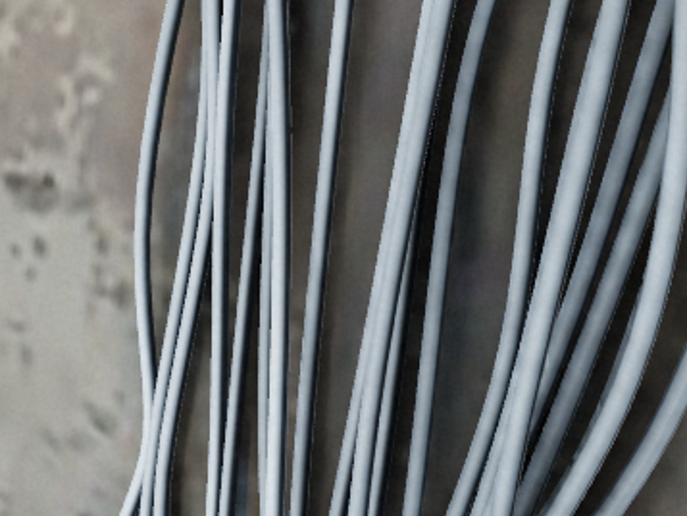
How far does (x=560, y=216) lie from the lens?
9.6 cm

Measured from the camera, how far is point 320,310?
0.398ft

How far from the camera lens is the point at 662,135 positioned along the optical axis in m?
0.10

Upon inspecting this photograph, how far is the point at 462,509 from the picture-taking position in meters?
0.11

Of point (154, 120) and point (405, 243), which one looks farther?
point (154, 120)

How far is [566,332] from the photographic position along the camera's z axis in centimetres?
10.2

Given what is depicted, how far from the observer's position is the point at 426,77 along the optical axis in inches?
4.23

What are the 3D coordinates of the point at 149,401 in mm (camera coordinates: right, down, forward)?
(-42, 30, 132)

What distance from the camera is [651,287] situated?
0.09 m

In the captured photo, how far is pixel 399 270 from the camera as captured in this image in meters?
0.11

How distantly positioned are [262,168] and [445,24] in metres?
0.04

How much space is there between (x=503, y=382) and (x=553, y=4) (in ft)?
0.20

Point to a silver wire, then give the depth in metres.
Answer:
(374, 411), 0.104 metres

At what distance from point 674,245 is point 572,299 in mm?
16

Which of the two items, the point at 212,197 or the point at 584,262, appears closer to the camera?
the point at 584,262

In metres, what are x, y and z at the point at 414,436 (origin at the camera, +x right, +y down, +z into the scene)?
(0.012, 0.031, 0.108)

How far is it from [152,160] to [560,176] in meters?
0.08
